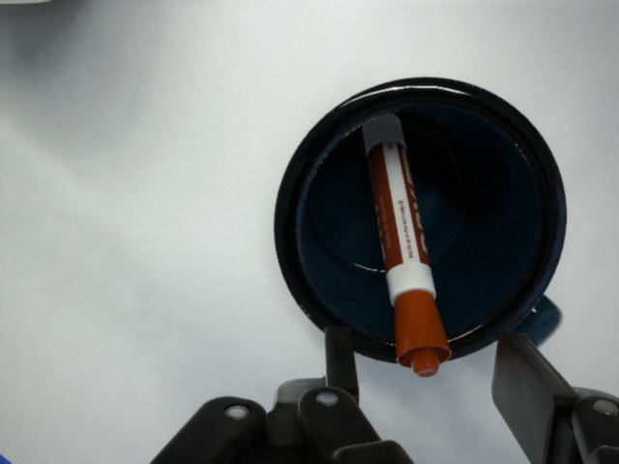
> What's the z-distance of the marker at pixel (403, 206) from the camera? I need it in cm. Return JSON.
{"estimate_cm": 23.0}
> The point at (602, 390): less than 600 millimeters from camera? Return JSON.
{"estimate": true}
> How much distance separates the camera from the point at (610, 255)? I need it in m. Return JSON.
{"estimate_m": 0.303}
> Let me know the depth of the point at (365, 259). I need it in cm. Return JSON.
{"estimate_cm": 28.8}
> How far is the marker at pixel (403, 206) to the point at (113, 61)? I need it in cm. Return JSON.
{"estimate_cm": 15.9}
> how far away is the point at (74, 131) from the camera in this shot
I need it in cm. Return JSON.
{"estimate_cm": 28.7}
